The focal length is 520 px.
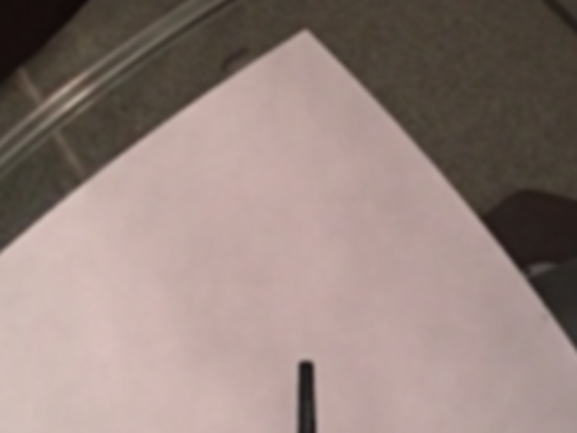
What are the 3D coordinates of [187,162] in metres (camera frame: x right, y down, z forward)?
(-0.052, -0.029, 0.264)

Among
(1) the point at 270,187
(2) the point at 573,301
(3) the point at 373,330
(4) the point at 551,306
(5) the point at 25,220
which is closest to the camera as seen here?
(3) the point at 373,330

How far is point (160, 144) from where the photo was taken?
0.879ft

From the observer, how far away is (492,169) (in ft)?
3.07

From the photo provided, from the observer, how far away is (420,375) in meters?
0.23

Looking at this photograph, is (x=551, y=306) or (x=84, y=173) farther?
(x=84, y=173)

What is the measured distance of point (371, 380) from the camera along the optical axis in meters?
0.23

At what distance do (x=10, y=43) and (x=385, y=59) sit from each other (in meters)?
0.79

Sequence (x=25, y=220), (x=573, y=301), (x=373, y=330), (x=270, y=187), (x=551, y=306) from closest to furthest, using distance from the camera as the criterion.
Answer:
(x=373, y=330), (x=270, y=187), (x=573, y=301), (x=551, y=306), (x=25, y=220)

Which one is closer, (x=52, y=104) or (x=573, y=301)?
(x=573, y=301)

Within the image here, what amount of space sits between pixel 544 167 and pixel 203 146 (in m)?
0.87

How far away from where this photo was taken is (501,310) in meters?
0.24

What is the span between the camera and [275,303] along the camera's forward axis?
9.55 inches

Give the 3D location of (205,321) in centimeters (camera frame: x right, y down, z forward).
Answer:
(-4.0, 5.0, 24.1)

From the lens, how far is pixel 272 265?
0.813 feet

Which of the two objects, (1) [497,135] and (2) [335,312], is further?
(1) [497,135]

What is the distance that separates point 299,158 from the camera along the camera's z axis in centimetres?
26.3

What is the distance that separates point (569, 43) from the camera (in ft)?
3.36

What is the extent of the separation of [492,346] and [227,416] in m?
0.13

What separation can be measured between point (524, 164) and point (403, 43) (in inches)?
13.71

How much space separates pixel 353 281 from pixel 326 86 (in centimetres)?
10.7

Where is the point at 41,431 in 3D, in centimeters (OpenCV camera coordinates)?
(-12.7, 10.7, 22.6)

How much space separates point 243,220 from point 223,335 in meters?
0.06
